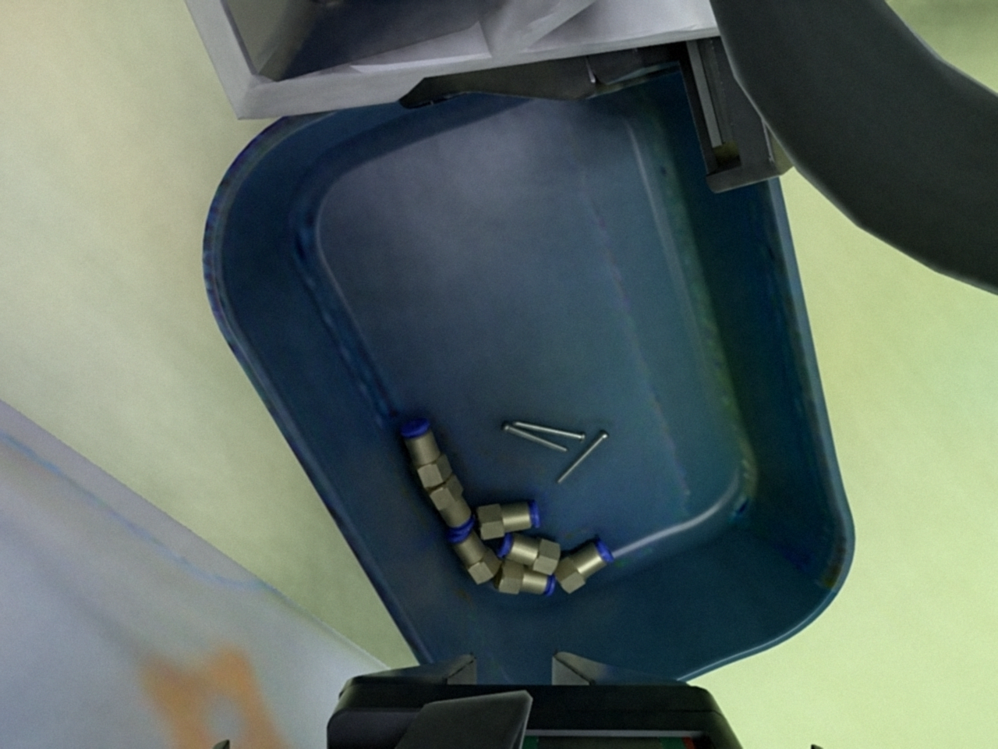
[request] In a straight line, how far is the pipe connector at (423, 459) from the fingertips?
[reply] 0.112 m.
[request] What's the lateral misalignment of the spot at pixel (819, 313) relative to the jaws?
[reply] Right: 0.134 m.
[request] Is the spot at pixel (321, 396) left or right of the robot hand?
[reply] Left.
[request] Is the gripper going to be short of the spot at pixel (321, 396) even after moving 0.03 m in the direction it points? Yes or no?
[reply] Yes.
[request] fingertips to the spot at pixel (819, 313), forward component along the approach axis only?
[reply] 0.105 m.
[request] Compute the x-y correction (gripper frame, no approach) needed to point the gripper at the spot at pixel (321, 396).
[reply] Left: 0.068 m, up: 0.077 m.
